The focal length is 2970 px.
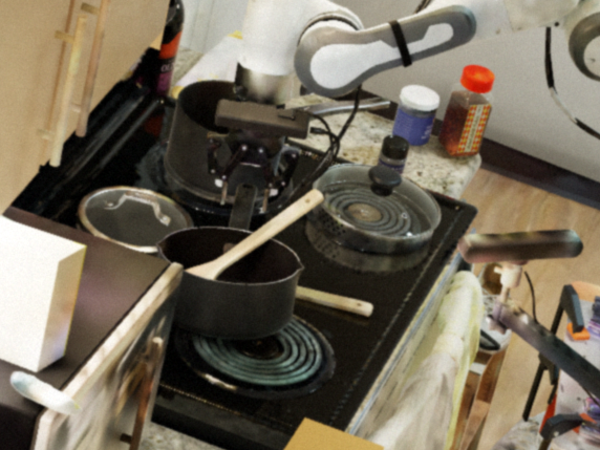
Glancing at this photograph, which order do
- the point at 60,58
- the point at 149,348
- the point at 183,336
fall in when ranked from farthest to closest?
the point at 183,336
the point at 149,348
the point at 60,58

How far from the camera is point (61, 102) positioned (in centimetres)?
343.0

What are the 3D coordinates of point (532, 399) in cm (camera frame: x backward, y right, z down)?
(-489.1, 38.3, 28.7)

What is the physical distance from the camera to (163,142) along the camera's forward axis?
185.36 inches

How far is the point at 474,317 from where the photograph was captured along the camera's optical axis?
4.686 metres

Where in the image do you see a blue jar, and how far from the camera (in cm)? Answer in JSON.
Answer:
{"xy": [419, 127], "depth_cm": 496.0}

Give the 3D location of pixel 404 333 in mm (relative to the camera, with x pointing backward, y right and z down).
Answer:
(-4390, 154, 160)

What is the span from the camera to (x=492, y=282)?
5.409 m

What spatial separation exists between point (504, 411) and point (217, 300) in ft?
5.935

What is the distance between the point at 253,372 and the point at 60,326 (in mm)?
556

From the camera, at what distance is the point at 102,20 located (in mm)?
3455

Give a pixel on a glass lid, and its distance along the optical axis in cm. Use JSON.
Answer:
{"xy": [381, 208], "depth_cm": 458.0}

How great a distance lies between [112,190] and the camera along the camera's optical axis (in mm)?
4541

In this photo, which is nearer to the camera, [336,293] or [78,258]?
[78,258]

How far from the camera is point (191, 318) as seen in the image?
13.811ft

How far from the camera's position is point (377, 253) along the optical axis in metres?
4.566

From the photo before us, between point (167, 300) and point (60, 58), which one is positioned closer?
point (60, 58)

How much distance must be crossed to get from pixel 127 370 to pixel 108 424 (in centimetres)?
7.5

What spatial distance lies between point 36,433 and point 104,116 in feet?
3.553
